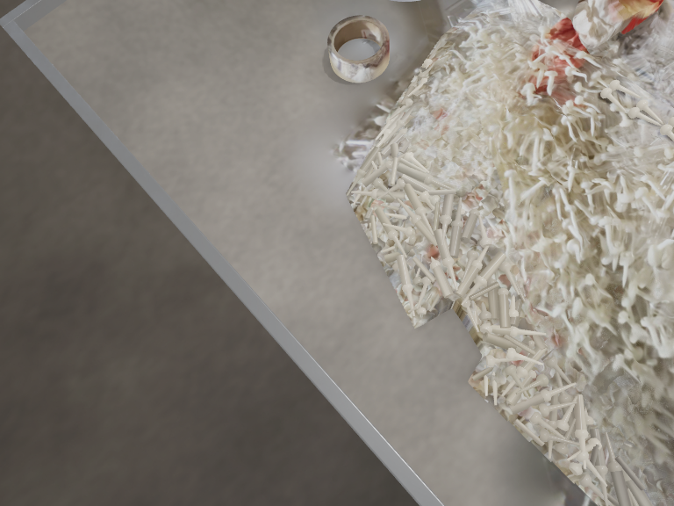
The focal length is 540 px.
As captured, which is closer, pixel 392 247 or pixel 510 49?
pixel 392 247

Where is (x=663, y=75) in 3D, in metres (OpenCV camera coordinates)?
(0.482, -0.262, 0.805)

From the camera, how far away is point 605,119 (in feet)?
2.575

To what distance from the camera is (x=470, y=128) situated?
30.29 inches

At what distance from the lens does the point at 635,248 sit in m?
0.704

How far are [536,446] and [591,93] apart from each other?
19.92 inches

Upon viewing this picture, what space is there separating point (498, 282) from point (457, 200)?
125mm

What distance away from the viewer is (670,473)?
0.632 metres

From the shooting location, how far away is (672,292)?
689 mm

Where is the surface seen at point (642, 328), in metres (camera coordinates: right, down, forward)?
(0.385, 0.096, 0.686)

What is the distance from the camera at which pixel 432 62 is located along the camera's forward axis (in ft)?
2.786

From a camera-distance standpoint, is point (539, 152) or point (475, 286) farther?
point (539, 152)

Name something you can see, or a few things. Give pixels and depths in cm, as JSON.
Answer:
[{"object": "cream tape roll", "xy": [346, 30], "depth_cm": 87.0}]

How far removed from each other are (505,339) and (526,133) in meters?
0.293

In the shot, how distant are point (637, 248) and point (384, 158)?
0.354 metres

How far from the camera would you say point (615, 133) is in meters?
0.779

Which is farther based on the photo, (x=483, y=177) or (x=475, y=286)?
(x=483, y=177)

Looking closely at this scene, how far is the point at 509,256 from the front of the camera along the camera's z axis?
2.286 feet
